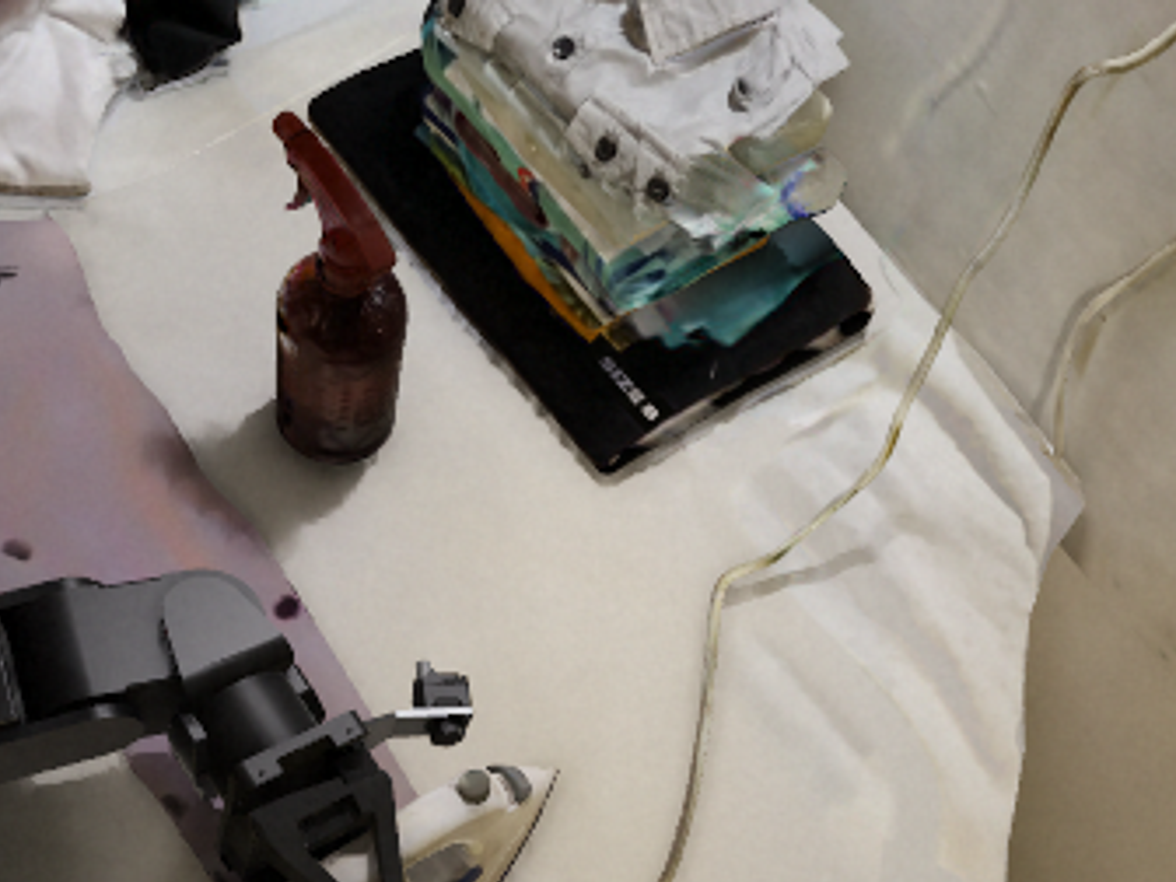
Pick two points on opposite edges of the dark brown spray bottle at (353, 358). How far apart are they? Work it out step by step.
Real span ≈ 6.9 cm
Edges: (276, 358), (401, 358)
Span in pixels = 401 − 276 = 125 px
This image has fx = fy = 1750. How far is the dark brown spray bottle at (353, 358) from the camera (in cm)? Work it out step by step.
Depth = focal length × real span ÷ span in pixels = 1750 × 6.9 ÷ 125 = 96.6 cm
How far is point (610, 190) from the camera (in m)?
0.974
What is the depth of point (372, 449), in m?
1.044
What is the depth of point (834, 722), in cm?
104.2
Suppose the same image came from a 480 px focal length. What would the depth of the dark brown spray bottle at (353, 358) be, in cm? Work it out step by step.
Depth = focal length × real span ÷ span in pixels = 480 × 6.9 ÷ 125 = 26.5 cm
